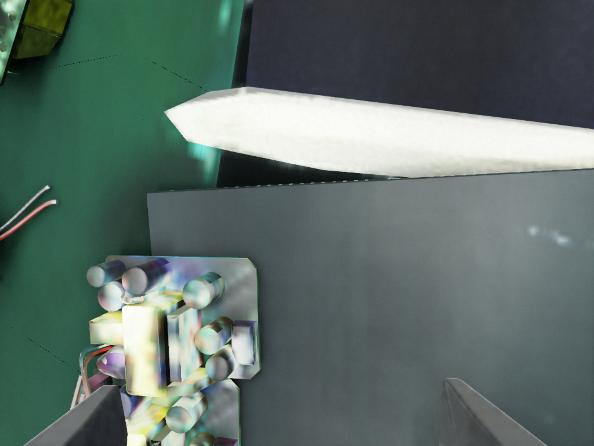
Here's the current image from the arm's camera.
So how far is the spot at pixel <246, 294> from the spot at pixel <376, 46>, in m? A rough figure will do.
The distance is about 0.08 m.
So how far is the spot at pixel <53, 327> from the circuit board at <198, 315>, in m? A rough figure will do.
The distance is about 0.06 m.
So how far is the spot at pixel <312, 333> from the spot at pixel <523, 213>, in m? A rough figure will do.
The distance is about 0.07 m.
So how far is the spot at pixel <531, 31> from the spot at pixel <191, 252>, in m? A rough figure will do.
The distance is about 0.11 m.
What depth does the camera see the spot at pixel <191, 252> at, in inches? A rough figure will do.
7 in.
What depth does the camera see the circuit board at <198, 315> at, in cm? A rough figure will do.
Somewhere near 16 cm.
